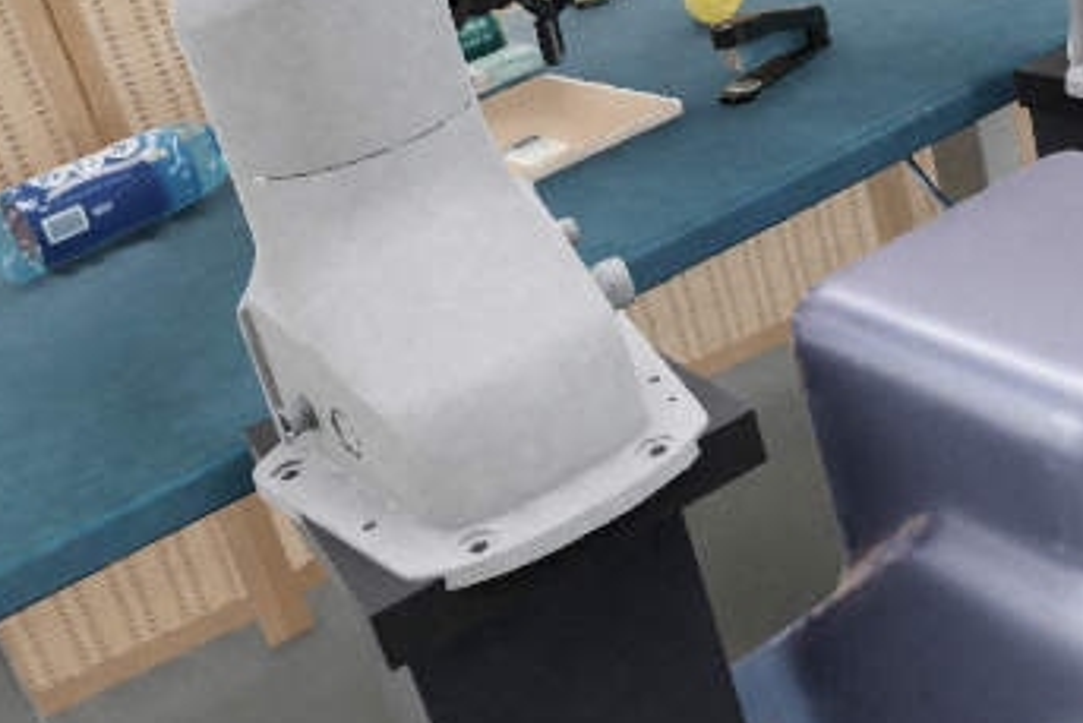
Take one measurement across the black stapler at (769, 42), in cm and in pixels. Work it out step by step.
Physical size ≈ 5.6 cm
Edges: (764, 10), (777, 84)
Size in pixels = √((777 - 764)² + (84 - 10)²) = 75 px
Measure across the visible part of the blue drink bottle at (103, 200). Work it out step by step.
Physical size ≈ 6.5 cm
Edges: (85, 158), (119, 235)
Size in pixels = √((119 - 85)² + (235 - 158)²) = 84 px
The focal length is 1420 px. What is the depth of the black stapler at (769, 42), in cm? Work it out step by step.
Depth = focal length × physical size / size in pixels = 1420 × 5.6 / 75 = 106.0 cm
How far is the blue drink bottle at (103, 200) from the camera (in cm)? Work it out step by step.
Depth = focal length × physical size / size in pixels = 1420 × 6.5 / 84 = 109.9 cm
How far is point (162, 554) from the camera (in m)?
1.71
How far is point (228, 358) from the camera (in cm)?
83.3
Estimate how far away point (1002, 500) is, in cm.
56.0
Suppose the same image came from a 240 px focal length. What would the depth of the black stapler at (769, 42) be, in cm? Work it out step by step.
Depth = focal length × physical size / size in pixels = 240 × 5.6 / 75 = 17.9 cm
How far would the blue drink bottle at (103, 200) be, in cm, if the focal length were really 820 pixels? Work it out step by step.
Depth = focal length × physical size / size in pixels = 820 × 6.5 / 84 = 63.5 cm
